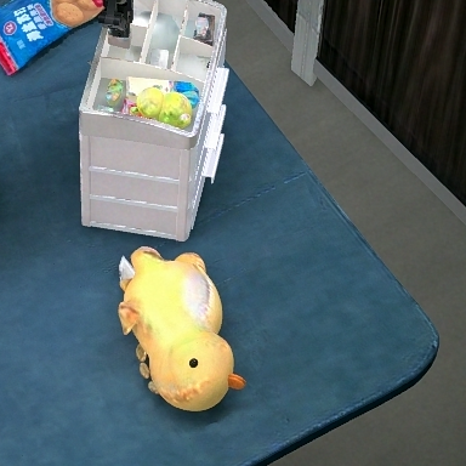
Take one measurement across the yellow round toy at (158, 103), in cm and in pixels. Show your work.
Real size ≈ 6.6 cm
Opposite edges: (138, 97), (191, 114)
Apparent size = √((191 − 138)² + (114 − 97)²) = 56 px
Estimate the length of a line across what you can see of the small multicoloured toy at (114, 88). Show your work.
Real size ≈ 3.3 cm
Opposite edges: (110, 105), (117, 78)
Apparent size = √((117 − 110)² + (105 − 78)²) = 28 px
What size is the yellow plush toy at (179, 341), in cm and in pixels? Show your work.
Real size ≈ 21.1 cm
Opposite edges: (151, 247), (200, 410)
Apparent size = √((200 − 151)² + (410 − 247)²) = 170 px
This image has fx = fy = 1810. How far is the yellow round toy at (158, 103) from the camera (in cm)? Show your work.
Distance from the camera = focal length × real size ÷ apparent size = 1810 × 6.6 ÷ 56 = 213.3 cm
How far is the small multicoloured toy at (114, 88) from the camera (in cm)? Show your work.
Distance from the camera = focal length × real size ÷ apparent size = 1810 × 3.3 ÷ 28 = 213.3 cm
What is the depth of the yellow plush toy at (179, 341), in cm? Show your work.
Distance from the camera = focal length × real size ÷ apparent size = 1810 × 21.1 ÷ 170 = 224.7 cm
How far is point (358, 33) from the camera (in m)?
3.137
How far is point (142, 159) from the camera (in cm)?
218.2
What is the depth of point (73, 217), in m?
2.332
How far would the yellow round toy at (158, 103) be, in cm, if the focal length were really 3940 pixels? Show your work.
Distance from the camera = focal length × real size ÷ apparent size = 3940 × 6.6 ÷ 56 = 464.4 cm
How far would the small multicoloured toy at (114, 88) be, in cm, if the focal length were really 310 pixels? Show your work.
Distance from the camera = focal length × real size ÷ apparent size = 310 × 3.3 ÷ 28 = 36.5 cm
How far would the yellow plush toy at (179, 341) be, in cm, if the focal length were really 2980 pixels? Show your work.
Distance from the camera = focal length × real size ÷ apparent size = 2980 × 21.1 ÷ 170 = 369.9 cm
